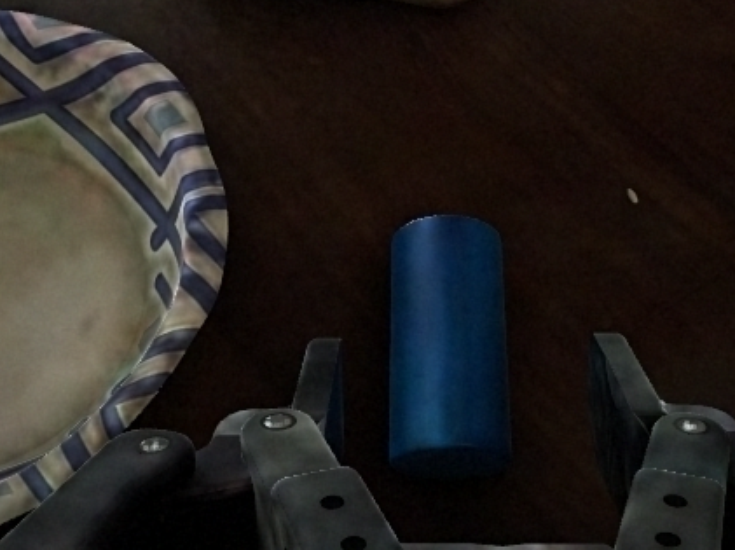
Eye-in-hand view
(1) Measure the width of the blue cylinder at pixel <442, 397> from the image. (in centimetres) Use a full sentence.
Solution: The width across the blue cylinder at pixel <442, 397> works out to 2.8 centimetres.
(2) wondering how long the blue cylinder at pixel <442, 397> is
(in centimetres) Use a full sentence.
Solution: The estimated length of the blue cylinder at pixel <442, 397> is 6.5 centimetres.
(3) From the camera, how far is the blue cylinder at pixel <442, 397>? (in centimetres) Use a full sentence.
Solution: Relative to the camera, the blue cylinder at pixel <442, 397> sits at a depth of 22.4 centimetres.
